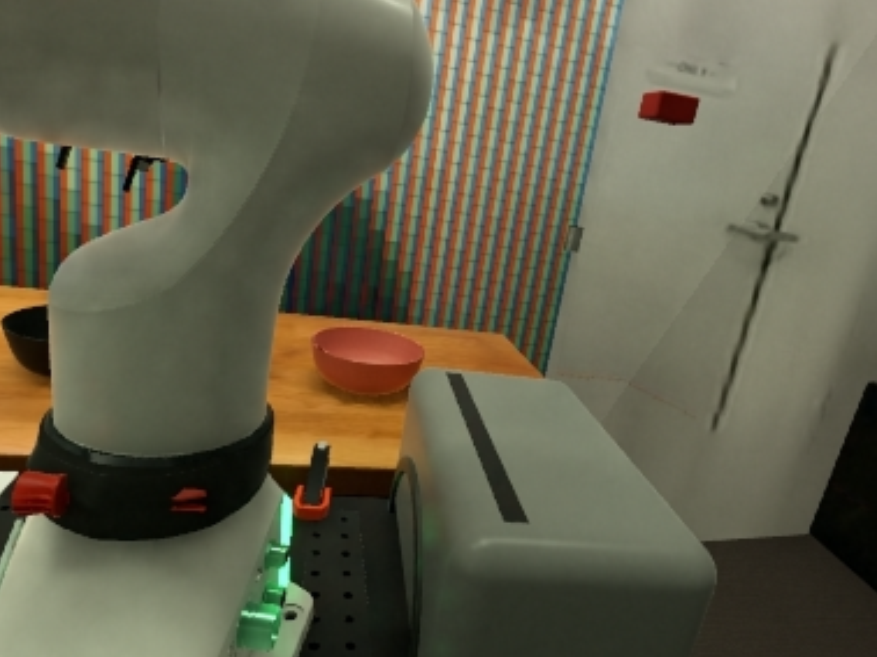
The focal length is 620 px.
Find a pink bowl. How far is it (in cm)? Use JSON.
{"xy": [390, 372], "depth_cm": 87.0}
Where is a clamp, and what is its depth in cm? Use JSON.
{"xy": [309, 500], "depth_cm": 56.5}
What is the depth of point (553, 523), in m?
0.365
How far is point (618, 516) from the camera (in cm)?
38.5
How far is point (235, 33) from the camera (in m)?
0.258
